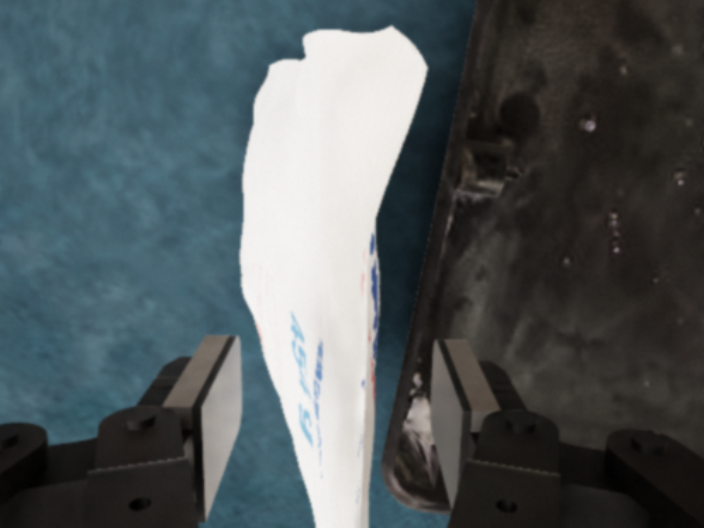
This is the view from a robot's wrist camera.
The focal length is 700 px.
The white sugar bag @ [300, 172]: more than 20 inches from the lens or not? No
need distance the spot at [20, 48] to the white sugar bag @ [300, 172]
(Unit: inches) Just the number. 6
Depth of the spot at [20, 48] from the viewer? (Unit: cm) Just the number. 27
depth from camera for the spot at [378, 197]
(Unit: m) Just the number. 0.11
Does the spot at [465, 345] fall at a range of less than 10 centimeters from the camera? No
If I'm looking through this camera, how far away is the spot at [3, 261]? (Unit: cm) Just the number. 29
